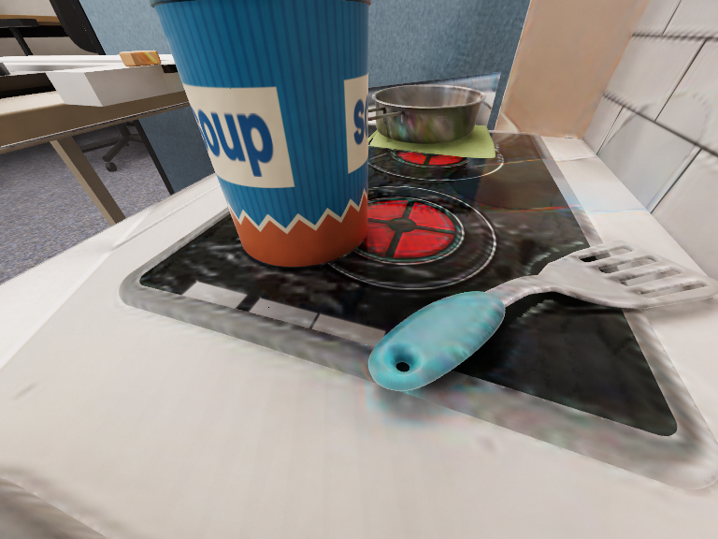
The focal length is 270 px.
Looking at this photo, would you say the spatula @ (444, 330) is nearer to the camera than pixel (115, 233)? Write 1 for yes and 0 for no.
1
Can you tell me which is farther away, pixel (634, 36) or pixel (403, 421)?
pixel (634, 36)
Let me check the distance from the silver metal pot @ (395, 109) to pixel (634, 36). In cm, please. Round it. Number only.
18
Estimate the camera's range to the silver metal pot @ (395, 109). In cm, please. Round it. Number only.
22
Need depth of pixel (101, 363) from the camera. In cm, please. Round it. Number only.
9
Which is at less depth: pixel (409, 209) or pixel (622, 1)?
pixel (409, 209)
